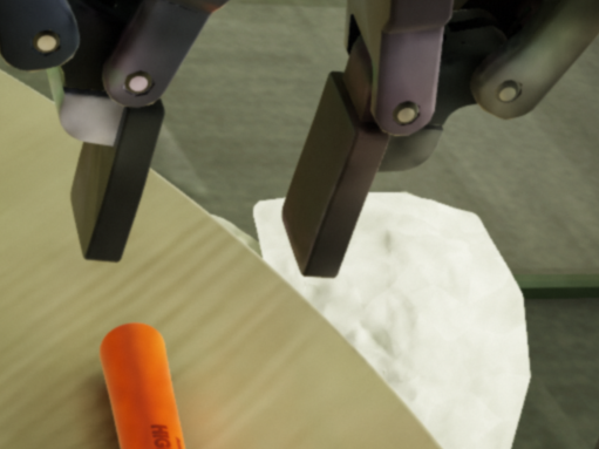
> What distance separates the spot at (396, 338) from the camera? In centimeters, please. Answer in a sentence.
It's roughly 177.2 centimeters from the lens.
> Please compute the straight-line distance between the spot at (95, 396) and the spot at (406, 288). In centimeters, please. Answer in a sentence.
It comes to 126.9 centimeters.
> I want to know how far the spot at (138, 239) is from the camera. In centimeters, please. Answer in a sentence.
It's about 63.3 centimeters away.
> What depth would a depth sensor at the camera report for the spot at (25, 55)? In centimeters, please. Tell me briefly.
35.3 centimeters from the camera.
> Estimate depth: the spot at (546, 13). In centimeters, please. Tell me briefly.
Approximately 37.6 centimeters.
